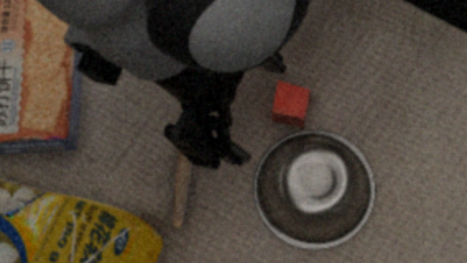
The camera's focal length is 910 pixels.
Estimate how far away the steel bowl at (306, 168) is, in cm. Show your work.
Actual span ≈ 13.2 cm
Edges: (253, 189), (376, 189)
Span in pixels = 376 - 253 = 123 px
Depth = focal length · actual span / span in pixels = 910 · 13.2 / 123 = 97.7 cm
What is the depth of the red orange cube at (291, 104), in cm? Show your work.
Actual span ≈ 4.5 cm
Edges: (286, 124), (296, 85)
Span in pixels = √((296 - 286)² + (124 - 85)²) = 40 px
Depth = focal length · actual span / span in pixels = 910 · 4.5 / 40 = 102.4 cm
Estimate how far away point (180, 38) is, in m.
0.543
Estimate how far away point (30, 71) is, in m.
0.983
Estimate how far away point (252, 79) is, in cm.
102.4
